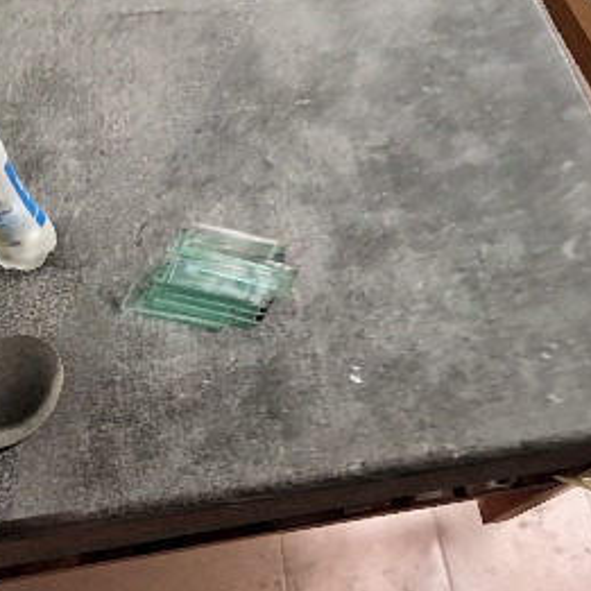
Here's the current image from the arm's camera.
Question: For the log: distance between the white water bottle seen at x=28, y=236 and point x=26, y=216 in cm? Round it.
Answer: 2

Question: Tell me how far into the scene the white water bottle seen at x=28, y=236 sits, measured from the camera. Give it in cm. Round it.
Answer: 60

Question: If you stretched a string from point x=12, y=408 straight to point x=19, y=191, how long would it be in cm? Round it.
Answer: 19

Question: I want to know how far point x=12, y=408 is from the camera. Give it in cm. Round it.
Answer: 58

Question: Camera-to-point x=26, y=216 range in cm? Round it.
Answer: 59

Question: Tell me how far into the scene point x=55, y=367 sits, measured from the camera. Give it in cm. Round it.
Answer: 58

Question: If I'm looking through this camera, how far away is point x=19, y=191 in cm? Round it.
Answer: 57

